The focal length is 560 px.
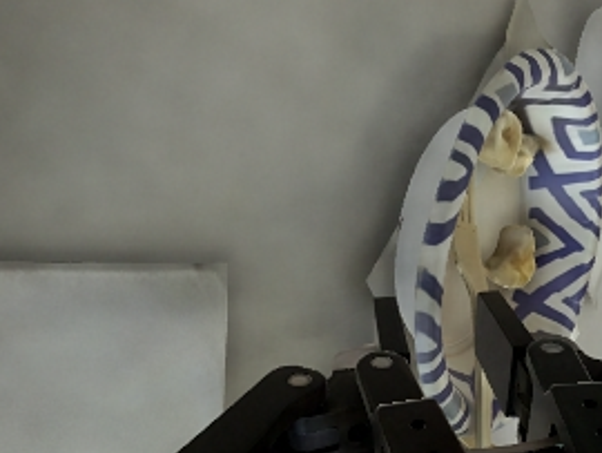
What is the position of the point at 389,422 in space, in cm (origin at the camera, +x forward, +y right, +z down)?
(9.3, 1.5, 3.4)

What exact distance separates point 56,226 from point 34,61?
35mm

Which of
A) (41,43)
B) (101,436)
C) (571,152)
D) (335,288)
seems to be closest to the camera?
(41,43)

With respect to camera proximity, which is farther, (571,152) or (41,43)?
(571,152)

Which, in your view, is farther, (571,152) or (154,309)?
(571,152)

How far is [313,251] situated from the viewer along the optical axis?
0.556ft

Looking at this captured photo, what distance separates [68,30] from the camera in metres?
0.107

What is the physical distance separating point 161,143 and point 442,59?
4.55 inches

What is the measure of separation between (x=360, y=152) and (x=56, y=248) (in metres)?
0.098

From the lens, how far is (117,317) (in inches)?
4.95

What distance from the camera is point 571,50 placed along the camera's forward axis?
27.6 cm

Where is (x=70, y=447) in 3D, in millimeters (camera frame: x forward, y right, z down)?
(121, -57, 53)

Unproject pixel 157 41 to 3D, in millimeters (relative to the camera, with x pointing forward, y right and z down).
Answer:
(122, -34, -42)

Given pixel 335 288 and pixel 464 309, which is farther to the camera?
pixel 464 309

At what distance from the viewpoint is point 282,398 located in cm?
11.0

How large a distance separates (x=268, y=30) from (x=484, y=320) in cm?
10.1

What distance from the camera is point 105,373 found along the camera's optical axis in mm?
126

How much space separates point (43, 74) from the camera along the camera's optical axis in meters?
0.106

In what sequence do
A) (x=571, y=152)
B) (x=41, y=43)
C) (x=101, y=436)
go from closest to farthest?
(x=41, y=43) < (x=101, y=436) < (x=571, y=152)

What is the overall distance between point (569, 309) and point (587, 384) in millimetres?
165

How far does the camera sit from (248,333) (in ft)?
0.518

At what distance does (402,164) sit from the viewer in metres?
0.190

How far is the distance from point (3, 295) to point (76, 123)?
40 mm
